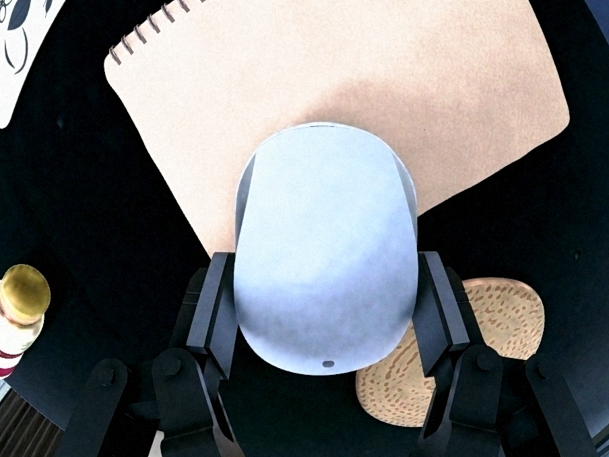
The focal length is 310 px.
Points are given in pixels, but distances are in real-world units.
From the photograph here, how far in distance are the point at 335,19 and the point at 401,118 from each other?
5.4cm

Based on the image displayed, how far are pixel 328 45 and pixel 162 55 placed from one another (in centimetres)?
7.7

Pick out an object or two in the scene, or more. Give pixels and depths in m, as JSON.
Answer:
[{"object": "white mouse", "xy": [314, 290], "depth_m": 0.077}]

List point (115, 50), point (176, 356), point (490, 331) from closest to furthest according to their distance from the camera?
point (176, 356) → point (115, 50) → point (490, 331)

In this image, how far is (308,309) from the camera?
0.263ft

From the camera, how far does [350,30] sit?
11.5 centimetres

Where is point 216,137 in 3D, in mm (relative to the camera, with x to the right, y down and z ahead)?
(-40, -41, 133)

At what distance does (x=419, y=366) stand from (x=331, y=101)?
0.575ft

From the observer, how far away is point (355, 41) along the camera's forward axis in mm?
117

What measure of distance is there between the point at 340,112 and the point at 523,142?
10.2 centimetres

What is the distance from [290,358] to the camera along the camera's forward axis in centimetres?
10.2

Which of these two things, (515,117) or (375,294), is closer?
(375,294)

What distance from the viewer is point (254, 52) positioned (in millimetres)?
119

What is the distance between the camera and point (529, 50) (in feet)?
0.37

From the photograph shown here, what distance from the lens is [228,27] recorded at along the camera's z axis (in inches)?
4.50

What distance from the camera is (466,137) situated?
5.21 inches

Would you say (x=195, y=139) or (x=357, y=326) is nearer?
(x=357, y=326)

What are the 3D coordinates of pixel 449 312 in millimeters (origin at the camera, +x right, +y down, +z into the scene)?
(40, 24, 78)
